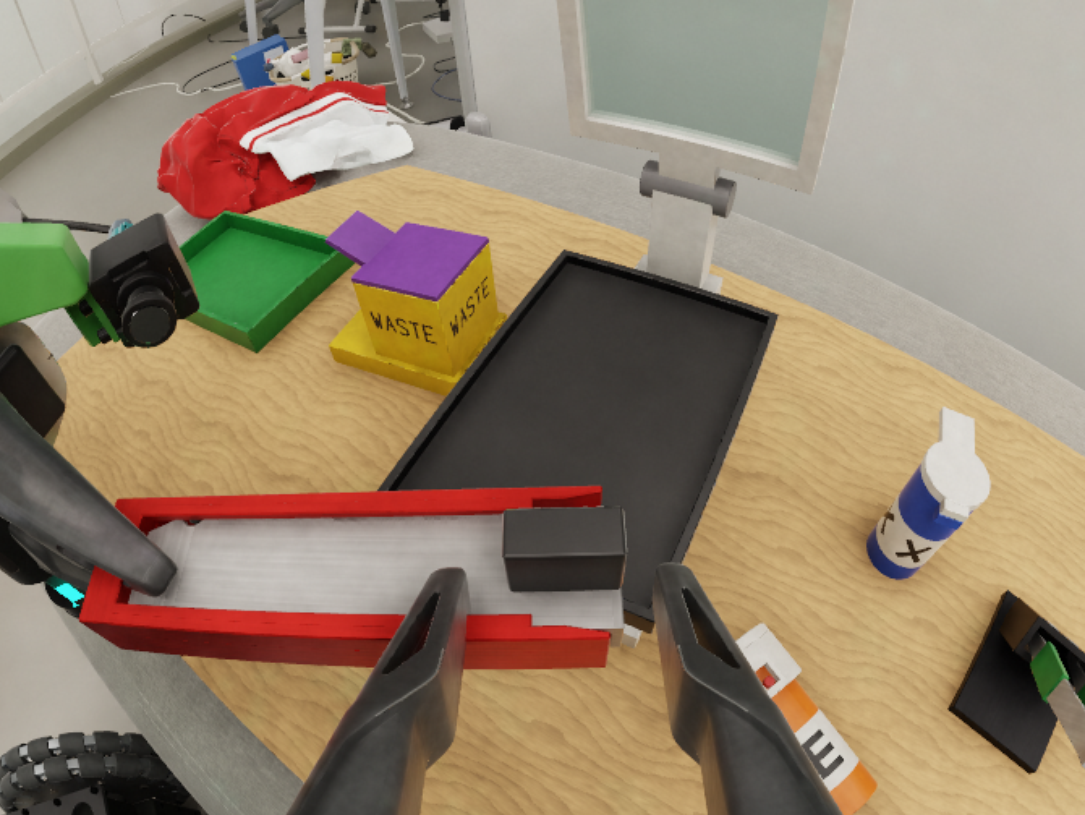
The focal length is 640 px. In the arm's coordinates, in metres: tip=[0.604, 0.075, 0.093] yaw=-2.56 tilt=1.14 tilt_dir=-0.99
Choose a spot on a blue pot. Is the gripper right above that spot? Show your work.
Blue pot: pixel (896, 537)
Spot straight below the gripper: (567, 584)
Offset right in the picture ≈ 0.123 m
Offset up in the picture ≈ 0.057 m
Picture right, in the arm's axes = (cos(yaw), sin(yaw)) = (cos(-2.56), sin(-2.56)) = (-0.836, -0.549)
Picture up, in the arm's axes = (-sin(yaw), cos(yaw)) = (0.549, -0.836)
Move = offset right × picture right + offset up × picture up = 0.123 × (-0.836, -0.549) + 0.057 × (0.549, -0.836) = (-0.072, -0.115) m
New position = tip + move = (0.604, 0.075) + (-0.072, -0.115) = (0.532, -0.040) m
Length of the move = √((-0.072)² + (-0.115)²) = 0.136 m
Lined up (within 0.02 m)? 0.136 ≥ 0.02, so no
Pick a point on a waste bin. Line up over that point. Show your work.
Waste bin: pixel (428, 277)
Spot straight below the gripper: (567, 584)
Offset right in the picture ≈ -0.053 m
Offset up in the picture ≈ 0.164 m
Picture right, in the arm's axes = (cos(yaw), sin(yaw)) = (cos(-2.56), sin(-2.56)) = (-0.836, -0.549)
Picture up, in the arm's axes = (-sin(yaw), cos(yaw)) = (0.549, -0.836)
Move = offset right × picture right + offset up × picture up = -0.053 × (-0.836, -0.549) + 0.164 × (0.549, -0.836) = (0.134, -0.108) m
New position = tip + move = (0.604, 0.075) + (0.134, -0.108) = (0.738, -0.033) m
Length of the move = √(0.134² + (-0.108)²) = 0.172 m
Lined up before the move (within 0.02 m)? 0.172 ≥ 0.02, so no
